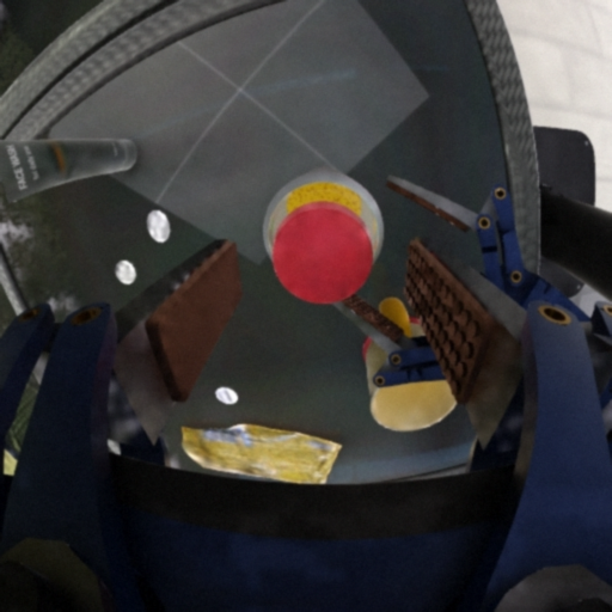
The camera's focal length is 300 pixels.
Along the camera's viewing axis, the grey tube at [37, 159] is 5.2 in out.
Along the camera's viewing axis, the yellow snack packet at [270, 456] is 17.1 in out.
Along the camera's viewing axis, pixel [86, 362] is 1.1 in out.
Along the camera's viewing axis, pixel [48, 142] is 5.6 in out.
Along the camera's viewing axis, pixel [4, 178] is 4.3 in out.
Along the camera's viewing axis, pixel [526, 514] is 0.5 in out.
